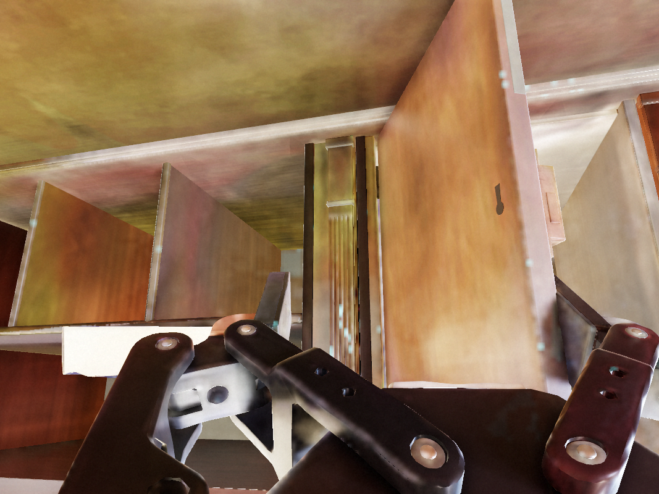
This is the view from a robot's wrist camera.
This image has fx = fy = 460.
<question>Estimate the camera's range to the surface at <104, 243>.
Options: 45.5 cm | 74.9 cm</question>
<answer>45.5 cm</answer>
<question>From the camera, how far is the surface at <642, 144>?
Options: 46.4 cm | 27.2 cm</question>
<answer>27.2 cm</answer>
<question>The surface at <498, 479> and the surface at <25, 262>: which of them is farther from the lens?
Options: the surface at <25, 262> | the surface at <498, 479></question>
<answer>the surface at <25, 262></answer>
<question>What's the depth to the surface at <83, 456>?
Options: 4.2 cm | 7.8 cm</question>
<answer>7.8 cm</answer>
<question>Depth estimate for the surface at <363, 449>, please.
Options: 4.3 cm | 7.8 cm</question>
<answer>7.8 cm</answer>
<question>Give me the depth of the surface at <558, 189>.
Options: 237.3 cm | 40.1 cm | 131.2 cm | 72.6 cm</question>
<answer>40.1 cm</answer>
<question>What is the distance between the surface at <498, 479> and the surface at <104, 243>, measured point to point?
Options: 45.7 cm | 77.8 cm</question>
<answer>45.7 cm</answer>
